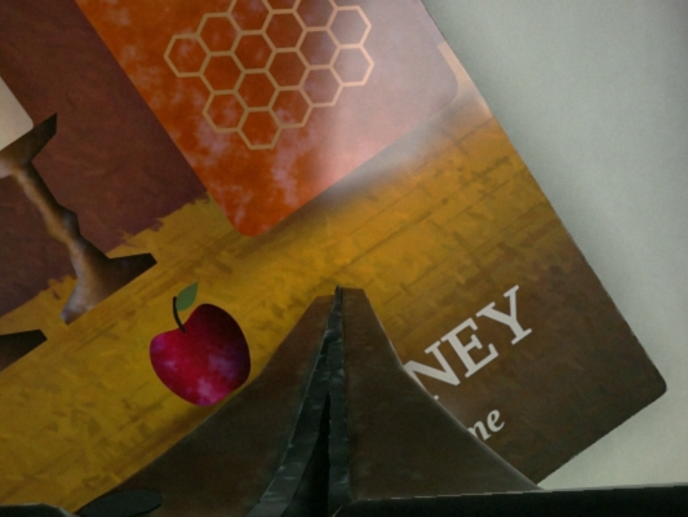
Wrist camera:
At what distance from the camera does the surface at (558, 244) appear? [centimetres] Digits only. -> 16.7
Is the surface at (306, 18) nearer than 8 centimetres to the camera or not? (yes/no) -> No
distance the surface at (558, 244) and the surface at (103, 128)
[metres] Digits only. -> 0.080
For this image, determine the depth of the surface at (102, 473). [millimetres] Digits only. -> 160
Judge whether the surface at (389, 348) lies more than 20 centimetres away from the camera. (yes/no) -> No
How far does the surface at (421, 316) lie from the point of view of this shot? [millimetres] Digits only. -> 166
